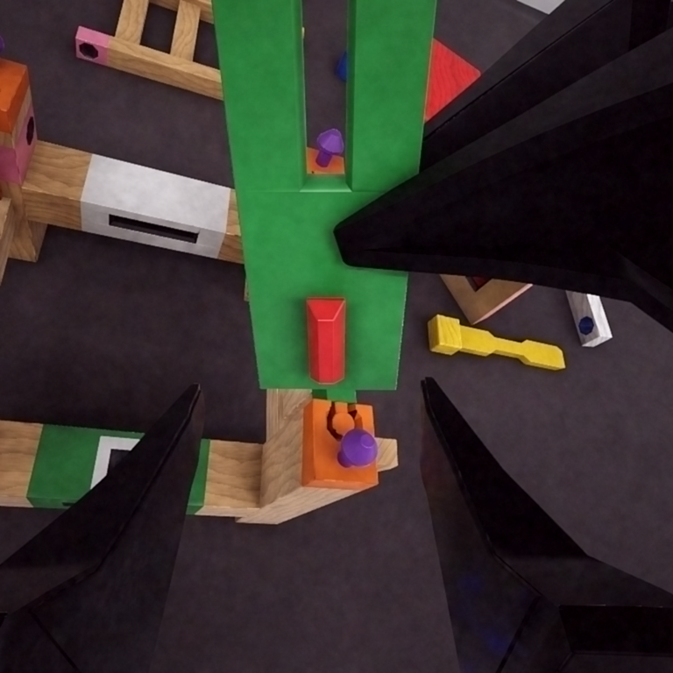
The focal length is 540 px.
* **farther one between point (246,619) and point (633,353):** Point (633,353).
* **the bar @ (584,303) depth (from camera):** 0.45 m.
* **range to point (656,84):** 0.08 m.
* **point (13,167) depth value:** 0.24 m.
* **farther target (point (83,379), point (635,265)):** Point (83,379).
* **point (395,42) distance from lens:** 0.10 m.
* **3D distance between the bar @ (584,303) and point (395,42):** 0.40 m.
